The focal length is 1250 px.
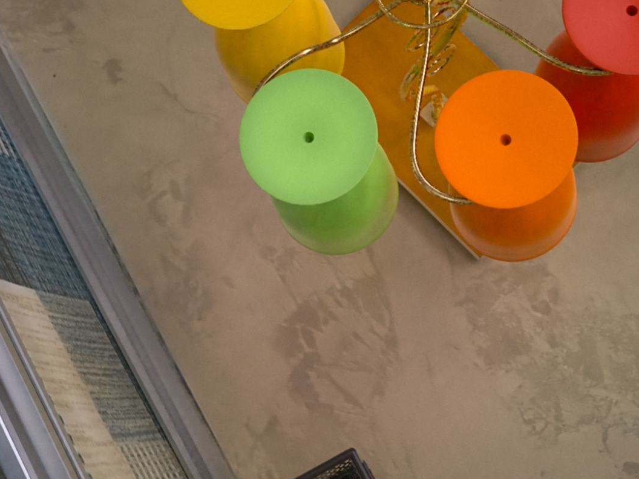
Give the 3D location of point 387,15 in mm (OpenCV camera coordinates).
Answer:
(38, -126, 703)

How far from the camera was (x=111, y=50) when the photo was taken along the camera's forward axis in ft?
3.492

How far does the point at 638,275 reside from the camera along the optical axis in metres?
0.978

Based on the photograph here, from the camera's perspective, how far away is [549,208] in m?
0.744

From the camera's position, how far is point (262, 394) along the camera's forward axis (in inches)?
39.27

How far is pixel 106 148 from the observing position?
1.049 metres

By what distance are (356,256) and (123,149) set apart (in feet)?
0.707

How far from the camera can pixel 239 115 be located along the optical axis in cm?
104.1

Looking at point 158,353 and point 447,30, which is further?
point 158,353

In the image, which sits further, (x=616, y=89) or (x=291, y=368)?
(x=291, y=368)

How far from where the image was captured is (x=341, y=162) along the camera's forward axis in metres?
0.673

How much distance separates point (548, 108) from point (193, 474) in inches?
19.77

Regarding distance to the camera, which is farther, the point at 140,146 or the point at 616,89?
the point at 140,146

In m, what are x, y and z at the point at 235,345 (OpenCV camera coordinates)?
(-0.068, 0.085, 1.007)

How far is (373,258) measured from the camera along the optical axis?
3.302 ft

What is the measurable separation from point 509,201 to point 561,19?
1.339ft

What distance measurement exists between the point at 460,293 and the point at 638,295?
138 mm
